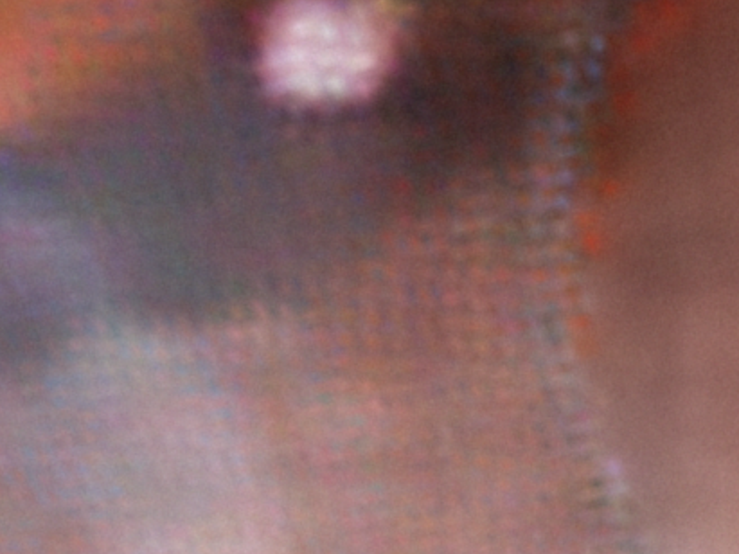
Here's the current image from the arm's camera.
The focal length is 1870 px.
- What's the depth of the spot at pixel (x=709, y=99) in this frame?
- 101mm
- I want to know how far the spot at pixel (x=597, y=295) is from the camera.
- 108mm
- In this picture, how far from the camera is the spot at pixel (x=256, y=299)?
- 112mm
- How far is the spot at pixel (x=714, y=245) from me, looking through this camera?
- 105mm
